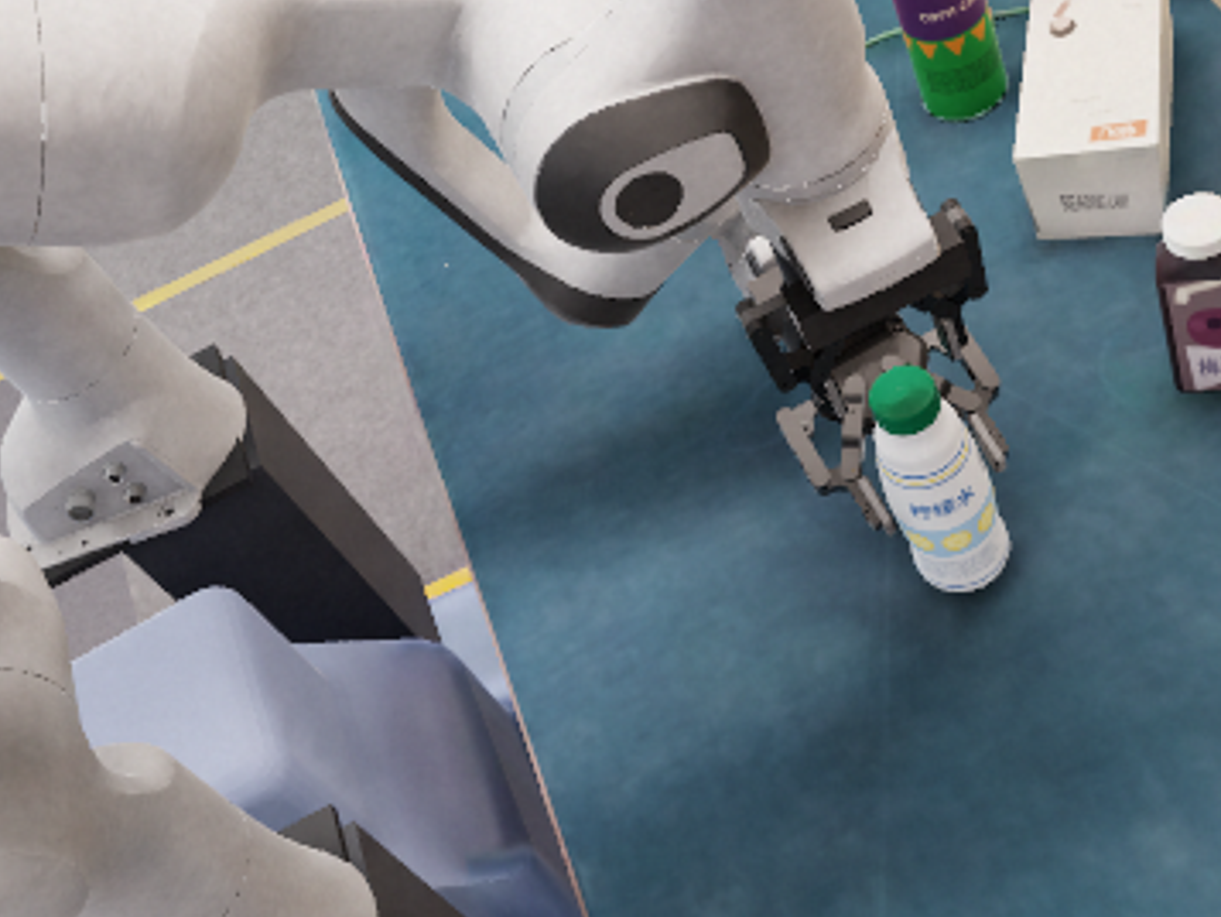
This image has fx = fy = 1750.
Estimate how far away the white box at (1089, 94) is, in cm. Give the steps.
True size ≈ 10.8 cm
Edge pixels: (1019, 92), (1169, 98)
Size in pixels = √((1169 − 1019)² + (98 − 92)²) = 150 px
Depth = focal length × true size / size in pixels = 1750 × 10.8 / 150 = 126.0 cm
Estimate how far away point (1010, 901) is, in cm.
104.8
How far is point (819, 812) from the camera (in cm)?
112.0
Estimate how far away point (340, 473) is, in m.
2.477
